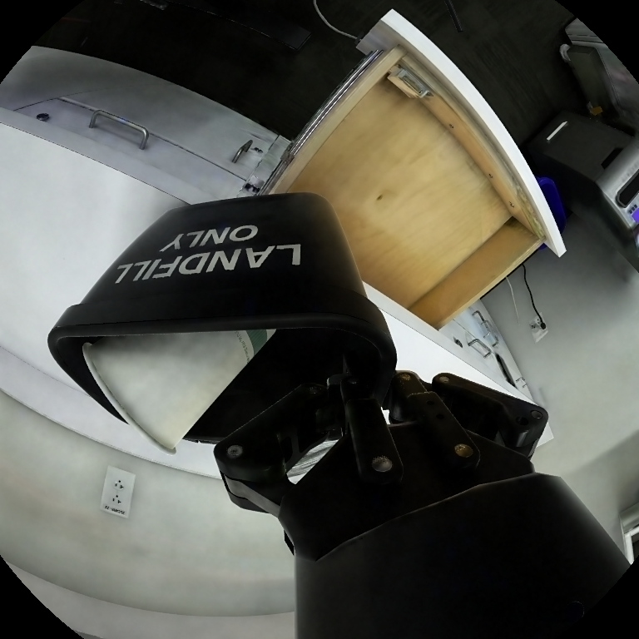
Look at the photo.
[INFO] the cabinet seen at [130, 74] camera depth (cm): 43.5
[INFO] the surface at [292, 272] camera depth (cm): 11.6
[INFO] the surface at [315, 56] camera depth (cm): 62.5
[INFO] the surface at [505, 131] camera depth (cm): 20.2
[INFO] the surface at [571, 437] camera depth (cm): 66.7
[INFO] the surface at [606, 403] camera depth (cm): 58.6
